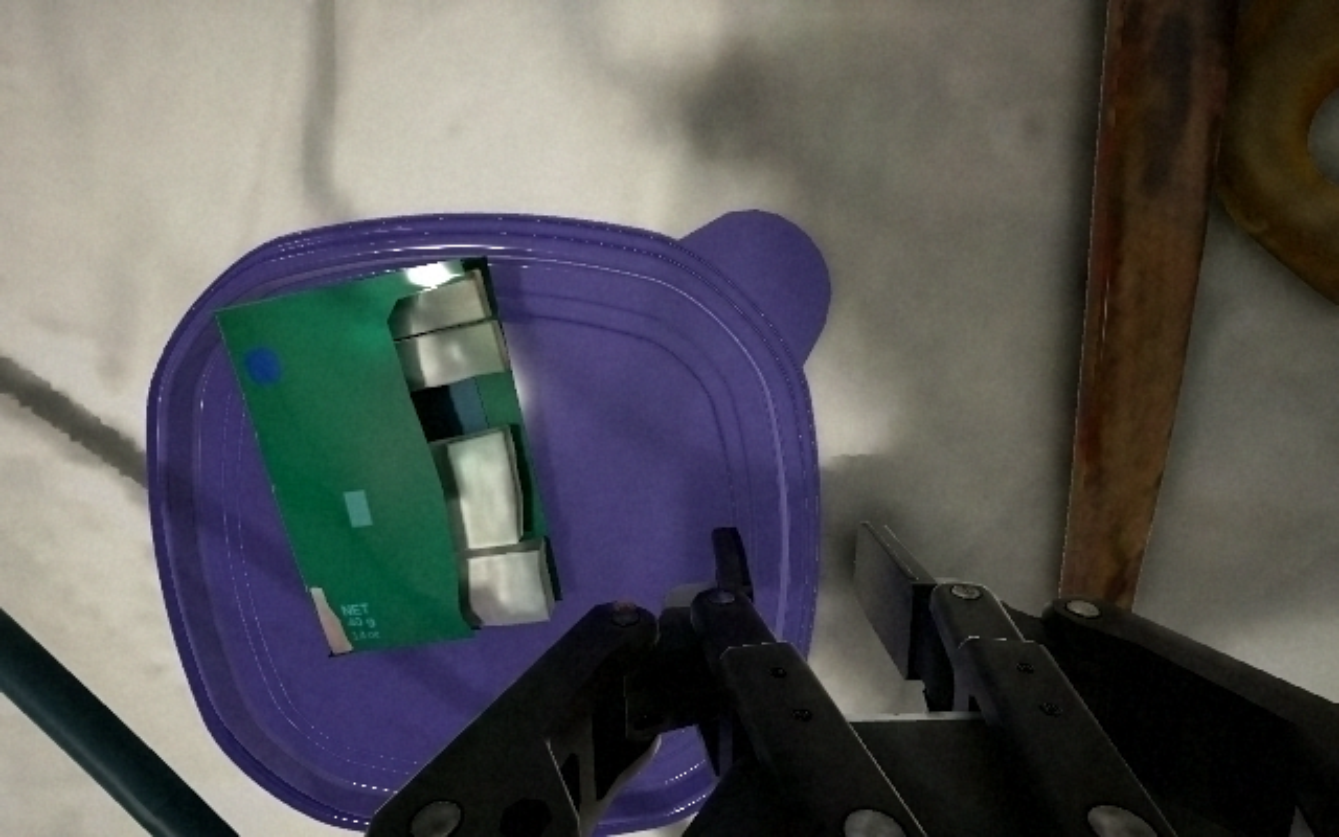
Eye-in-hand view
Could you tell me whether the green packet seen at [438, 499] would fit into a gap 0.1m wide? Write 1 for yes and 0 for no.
1
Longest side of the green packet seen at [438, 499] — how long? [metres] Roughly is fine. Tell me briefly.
It comes to about 0.09m.
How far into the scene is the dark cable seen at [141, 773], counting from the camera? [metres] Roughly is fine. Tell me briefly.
I'd estimate 0.12m.
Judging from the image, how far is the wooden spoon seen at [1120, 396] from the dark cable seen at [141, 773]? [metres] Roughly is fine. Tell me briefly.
It's about 0.22m.
